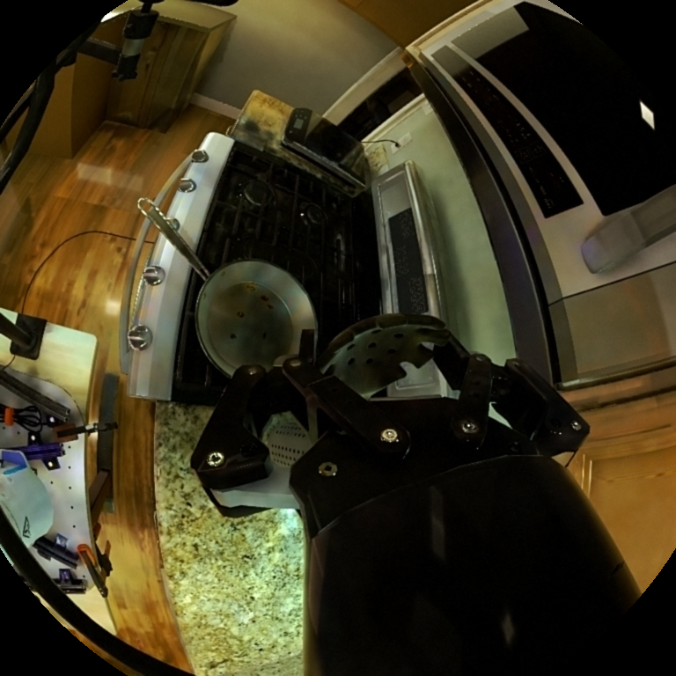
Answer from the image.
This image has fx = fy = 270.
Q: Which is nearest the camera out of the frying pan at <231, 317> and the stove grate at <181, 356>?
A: stove grate
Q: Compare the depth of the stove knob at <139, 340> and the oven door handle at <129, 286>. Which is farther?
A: oven door handle
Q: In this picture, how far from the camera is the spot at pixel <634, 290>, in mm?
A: 127
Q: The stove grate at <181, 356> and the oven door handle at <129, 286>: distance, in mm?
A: 217
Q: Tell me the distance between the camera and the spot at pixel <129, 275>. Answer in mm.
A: 471
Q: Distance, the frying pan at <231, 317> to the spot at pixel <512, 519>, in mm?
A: 565
